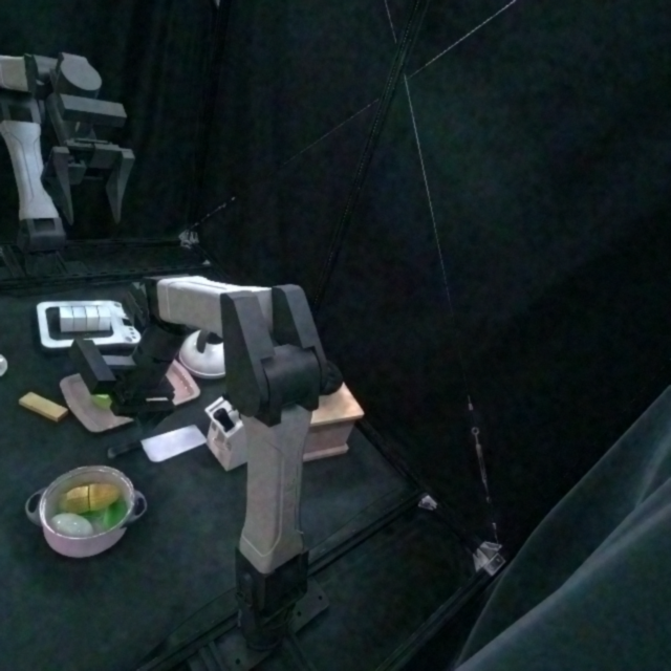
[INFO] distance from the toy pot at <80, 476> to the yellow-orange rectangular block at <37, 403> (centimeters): 20
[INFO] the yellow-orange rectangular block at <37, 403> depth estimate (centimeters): 78
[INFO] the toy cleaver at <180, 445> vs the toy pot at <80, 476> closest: toy pot
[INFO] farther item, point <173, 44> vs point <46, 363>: point <173, 44>
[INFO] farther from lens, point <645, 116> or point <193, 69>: point <193, 69>
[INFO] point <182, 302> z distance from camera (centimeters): 56
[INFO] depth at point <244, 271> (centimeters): 125
